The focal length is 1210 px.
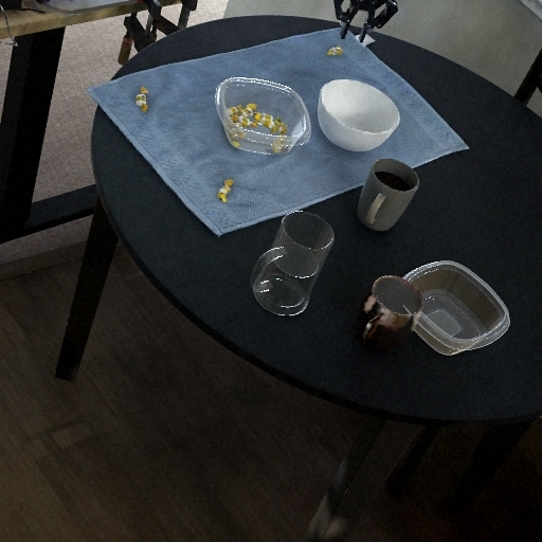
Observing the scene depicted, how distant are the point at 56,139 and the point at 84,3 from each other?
0.878 m

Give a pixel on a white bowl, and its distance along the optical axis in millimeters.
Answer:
(367, 116), 2341 millimeters

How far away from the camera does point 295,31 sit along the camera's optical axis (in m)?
2.530

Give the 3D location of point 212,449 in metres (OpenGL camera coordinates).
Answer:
(-0.129, -0.392, -2.654)

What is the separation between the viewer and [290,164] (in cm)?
220.5

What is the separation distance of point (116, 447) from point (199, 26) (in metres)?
0.902

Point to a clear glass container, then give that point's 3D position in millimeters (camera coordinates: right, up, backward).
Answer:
(286, 289), at (24, -29, -1892)

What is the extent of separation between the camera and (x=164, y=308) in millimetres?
2910

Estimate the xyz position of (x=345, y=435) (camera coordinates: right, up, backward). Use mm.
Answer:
(173, -381, -2791)

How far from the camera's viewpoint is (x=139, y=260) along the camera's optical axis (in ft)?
6.344

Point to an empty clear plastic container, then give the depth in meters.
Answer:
[450,302], 2.072 meters

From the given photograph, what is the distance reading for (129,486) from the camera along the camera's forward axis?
2.525m

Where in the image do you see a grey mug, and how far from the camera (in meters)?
(382, 192), 2.077 meters

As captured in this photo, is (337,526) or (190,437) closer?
(337,526)

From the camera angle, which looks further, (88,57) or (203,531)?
(88,57)

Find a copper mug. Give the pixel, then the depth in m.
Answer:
(383, 327), 1.883 m

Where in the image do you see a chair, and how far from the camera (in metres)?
(428, 438), 2.564 metres

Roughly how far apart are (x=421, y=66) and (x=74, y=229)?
3.212 ft

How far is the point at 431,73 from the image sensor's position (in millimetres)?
2569

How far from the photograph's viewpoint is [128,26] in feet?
8.206

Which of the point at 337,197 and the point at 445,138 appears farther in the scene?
the point at 445,138

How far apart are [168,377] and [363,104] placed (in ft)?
2.689

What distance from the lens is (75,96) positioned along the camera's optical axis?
3379 mm
